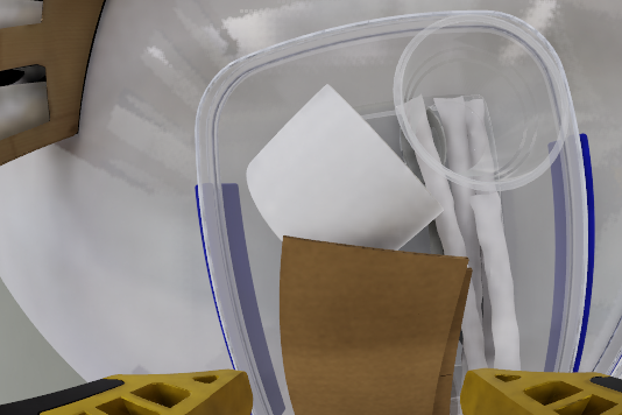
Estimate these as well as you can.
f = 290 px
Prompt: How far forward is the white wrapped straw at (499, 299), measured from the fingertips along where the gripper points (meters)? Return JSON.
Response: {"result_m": 0.032}

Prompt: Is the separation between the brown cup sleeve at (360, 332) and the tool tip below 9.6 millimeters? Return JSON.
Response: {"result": false}

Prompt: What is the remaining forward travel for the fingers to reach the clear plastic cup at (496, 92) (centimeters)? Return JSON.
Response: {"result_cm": 3.7}

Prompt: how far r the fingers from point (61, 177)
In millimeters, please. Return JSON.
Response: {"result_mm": 381}

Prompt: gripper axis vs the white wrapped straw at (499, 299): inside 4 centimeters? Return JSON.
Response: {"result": false}

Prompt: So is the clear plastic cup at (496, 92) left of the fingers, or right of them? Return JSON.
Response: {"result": "right"}

